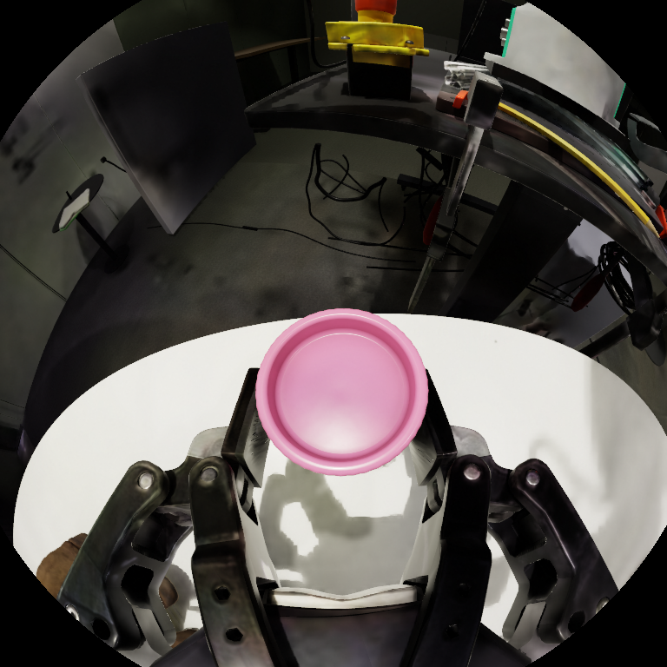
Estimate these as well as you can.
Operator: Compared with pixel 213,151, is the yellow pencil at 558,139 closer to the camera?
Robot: yes
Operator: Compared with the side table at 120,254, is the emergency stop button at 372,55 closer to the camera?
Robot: yes
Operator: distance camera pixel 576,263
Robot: about 45.1 cm
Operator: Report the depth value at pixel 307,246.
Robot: about 113.3 cm
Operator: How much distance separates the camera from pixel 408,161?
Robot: about 141.5 cm
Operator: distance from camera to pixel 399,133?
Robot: about 13.7 cm
